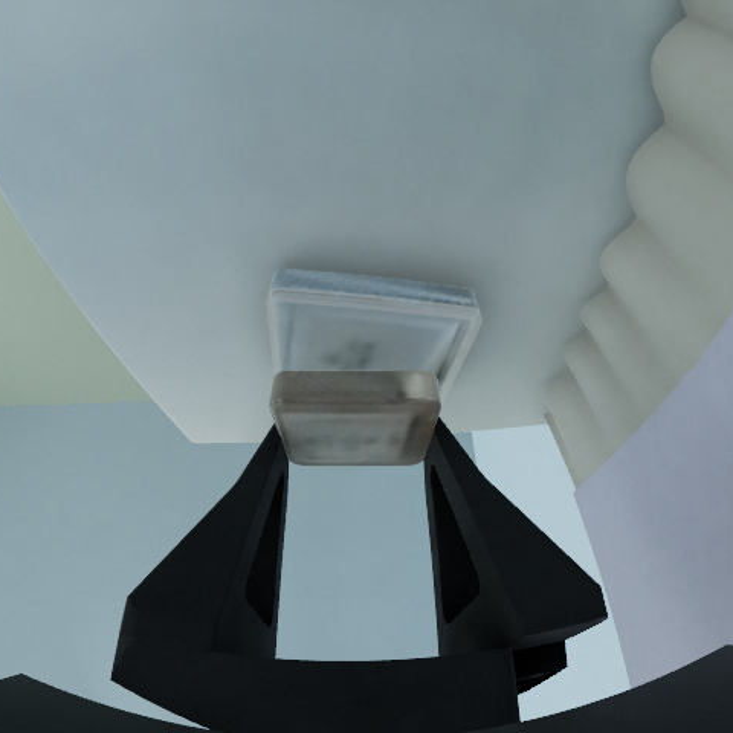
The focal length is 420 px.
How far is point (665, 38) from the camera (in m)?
0.063
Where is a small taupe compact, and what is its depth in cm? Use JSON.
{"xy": [313, 429], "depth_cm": 11.4}
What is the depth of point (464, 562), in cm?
10.8
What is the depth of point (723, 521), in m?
0.086
